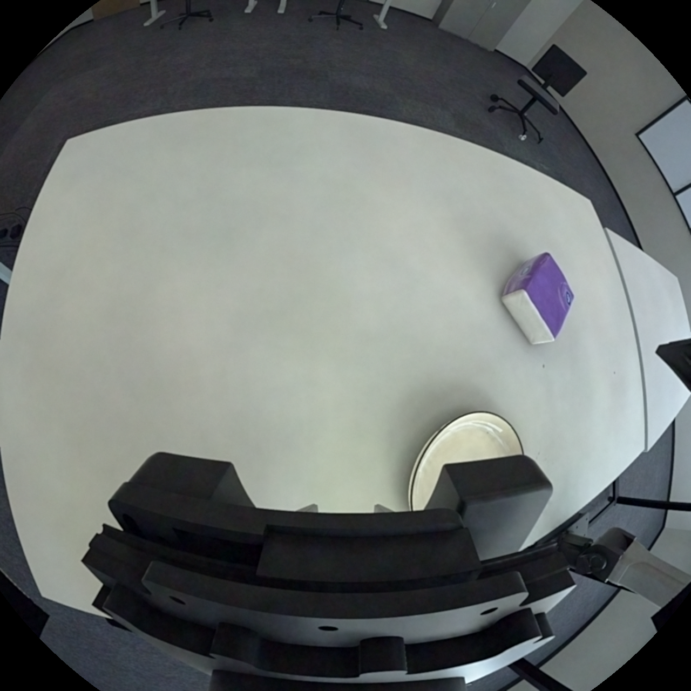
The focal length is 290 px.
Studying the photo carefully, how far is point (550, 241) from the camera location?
48.9 centimetres

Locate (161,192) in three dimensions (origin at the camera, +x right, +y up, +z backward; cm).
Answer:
(-25.4, 21.1, -31.0)

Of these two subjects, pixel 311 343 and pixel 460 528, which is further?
pixel 311 343

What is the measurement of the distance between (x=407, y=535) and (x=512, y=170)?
0.743 meters

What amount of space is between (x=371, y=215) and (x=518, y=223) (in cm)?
32.0

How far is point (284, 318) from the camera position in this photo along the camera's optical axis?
1.051 feet

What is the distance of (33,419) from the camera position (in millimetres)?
210

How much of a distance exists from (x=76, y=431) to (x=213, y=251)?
27.9 centimetres

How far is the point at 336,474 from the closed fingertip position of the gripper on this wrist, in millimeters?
167

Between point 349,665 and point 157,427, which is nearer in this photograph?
point 349,665

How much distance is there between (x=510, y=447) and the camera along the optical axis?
0.341m

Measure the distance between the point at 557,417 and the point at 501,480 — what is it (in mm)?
502

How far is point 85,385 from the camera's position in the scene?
0.244 meters

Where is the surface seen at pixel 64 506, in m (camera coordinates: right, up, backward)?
(-0.350, -0.200, -0.201)

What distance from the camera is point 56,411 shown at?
0.737ft

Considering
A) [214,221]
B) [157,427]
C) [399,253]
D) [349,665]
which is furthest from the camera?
[399,253]

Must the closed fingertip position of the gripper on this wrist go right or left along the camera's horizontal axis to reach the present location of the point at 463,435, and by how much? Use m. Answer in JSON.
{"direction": "right", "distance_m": 0.150}

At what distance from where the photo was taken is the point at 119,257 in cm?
28.1

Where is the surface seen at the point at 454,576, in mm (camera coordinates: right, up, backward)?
(14, -29, -27)

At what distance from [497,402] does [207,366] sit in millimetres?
377

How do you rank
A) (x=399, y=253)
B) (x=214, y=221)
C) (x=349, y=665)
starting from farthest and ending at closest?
(x=399, y=253)
(x=214, y=221)
(x=349, y=665)

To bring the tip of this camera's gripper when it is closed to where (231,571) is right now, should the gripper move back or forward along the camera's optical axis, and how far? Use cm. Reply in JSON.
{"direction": "back", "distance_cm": 10.9}

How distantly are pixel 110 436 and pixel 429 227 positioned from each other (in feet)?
1.657

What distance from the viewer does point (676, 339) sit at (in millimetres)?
721

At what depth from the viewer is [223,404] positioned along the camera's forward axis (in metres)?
0.286

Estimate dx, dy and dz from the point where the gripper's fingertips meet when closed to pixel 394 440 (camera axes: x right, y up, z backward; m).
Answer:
(0.057, -0.021, -0.182)
